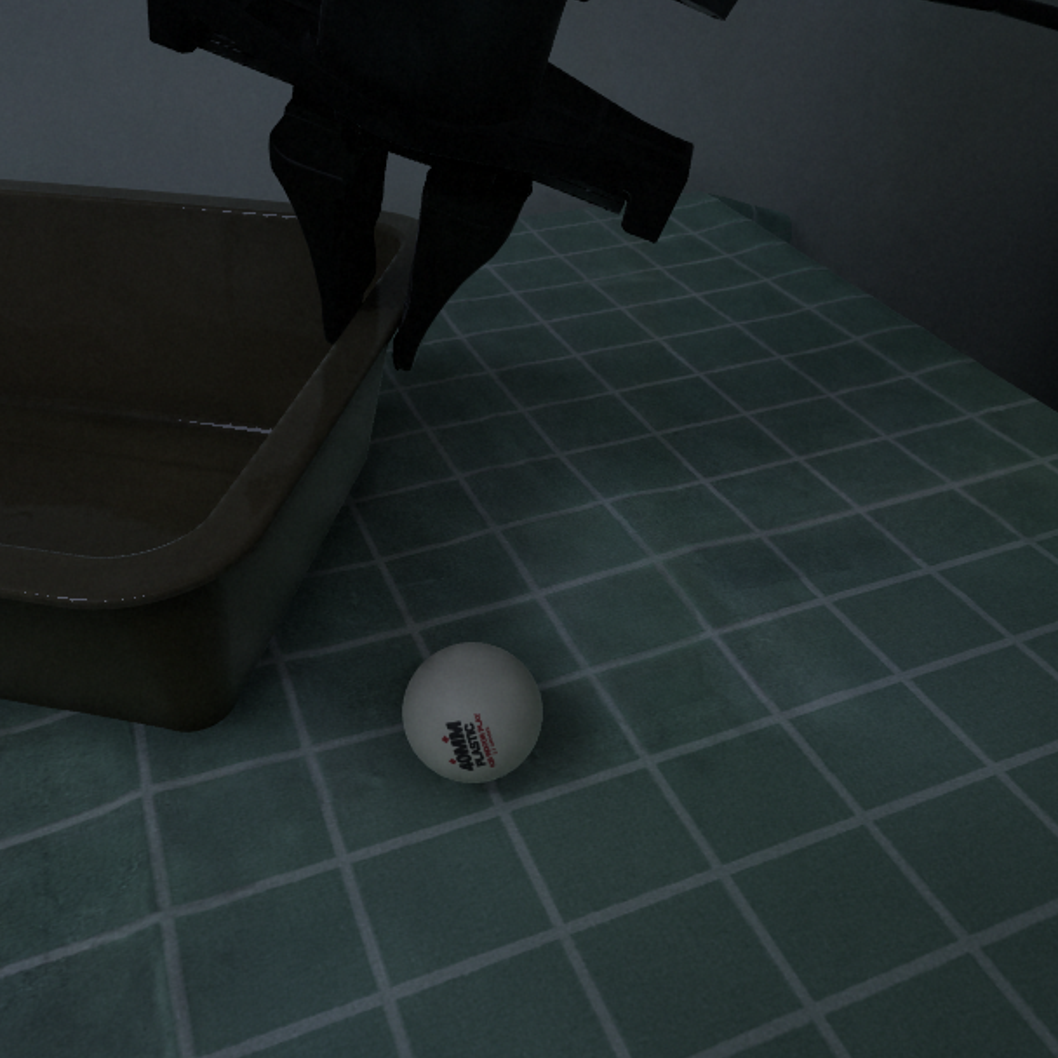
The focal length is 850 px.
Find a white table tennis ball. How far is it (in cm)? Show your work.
Location: (486, 689)
Endpoints: (472, 642), (472, 783)
Size in the image = 783 - 642 = 141 px
Actual size: about 3.9 cm
Depth = focal length * actual size / size in the image = 850 * 3.9 / 141 = 23.5 cm
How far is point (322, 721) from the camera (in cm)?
27.0
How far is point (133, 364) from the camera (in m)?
0.38
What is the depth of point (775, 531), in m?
0.33
